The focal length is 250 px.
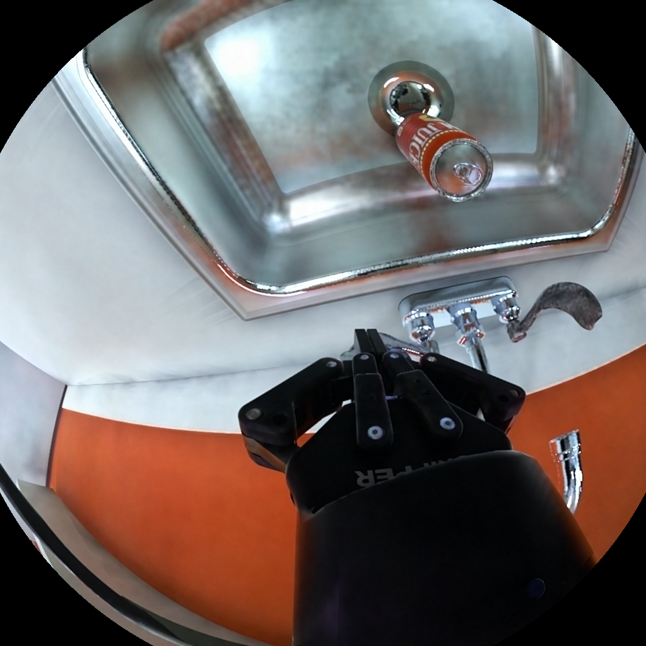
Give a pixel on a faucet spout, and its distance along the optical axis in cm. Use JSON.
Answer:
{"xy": [564, 457], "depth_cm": 7.5}

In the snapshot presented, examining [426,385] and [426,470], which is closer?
[426,470]

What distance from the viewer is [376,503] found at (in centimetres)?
3.7

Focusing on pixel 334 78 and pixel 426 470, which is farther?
pixel 334 78

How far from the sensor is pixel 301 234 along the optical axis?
0.277m

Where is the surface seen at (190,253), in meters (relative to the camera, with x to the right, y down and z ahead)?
(-0.116, -0.061, 0.194)

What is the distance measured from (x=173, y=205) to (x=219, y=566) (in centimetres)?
47.0

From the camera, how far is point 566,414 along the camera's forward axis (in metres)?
0.206

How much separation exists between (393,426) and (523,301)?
0.294m

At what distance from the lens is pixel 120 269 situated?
7.93 inches

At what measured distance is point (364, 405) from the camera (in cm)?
8.5

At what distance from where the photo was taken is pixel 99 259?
0.186m

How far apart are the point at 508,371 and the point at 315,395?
0.281 meters

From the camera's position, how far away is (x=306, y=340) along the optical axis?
32.1 centimetres

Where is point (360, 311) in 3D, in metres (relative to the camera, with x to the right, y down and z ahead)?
(0.041, -0.012, 0.271)

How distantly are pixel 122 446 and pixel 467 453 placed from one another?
26.80 inches

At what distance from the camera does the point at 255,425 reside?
3.25 inches

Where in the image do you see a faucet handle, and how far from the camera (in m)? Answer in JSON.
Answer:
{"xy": [585, 315], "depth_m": 0.107}

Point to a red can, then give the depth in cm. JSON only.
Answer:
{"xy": [452, 149], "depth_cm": 13.0}

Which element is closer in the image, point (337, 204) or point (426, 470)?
point (426, 470)
